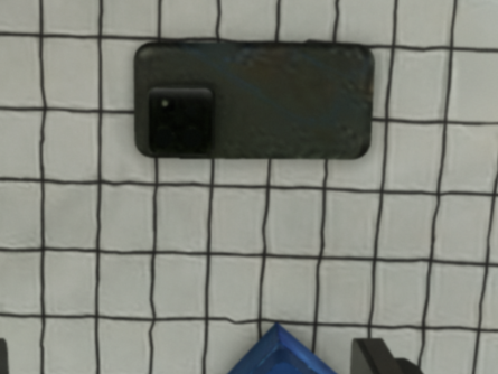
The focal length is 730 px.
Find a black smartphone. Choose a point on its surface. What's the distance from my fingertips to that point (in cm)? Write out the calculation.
Where the fingertips would meet: pixel (180, 364), depth ≈ 18.8 cm
Black smartphone: pixel (233, 114), depth ≈ 47.3 cm
Forward = object depth - fingertip depth = 47.3 - 18.8 = 28.5 cm
Right of the fingertips ≈ 2.2 cm
Down from the fingertips ≈ -9.8 cm
Total distance = sqrt(forward^2 + right^2 + down^2) = sqrt(28.5^2 + 2.2^2 + (-9.8)^2) = 30.2 cm
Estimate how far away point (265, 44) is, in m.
0.46
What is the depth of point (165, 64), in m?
0.47
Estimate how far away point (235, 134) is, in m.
0.47
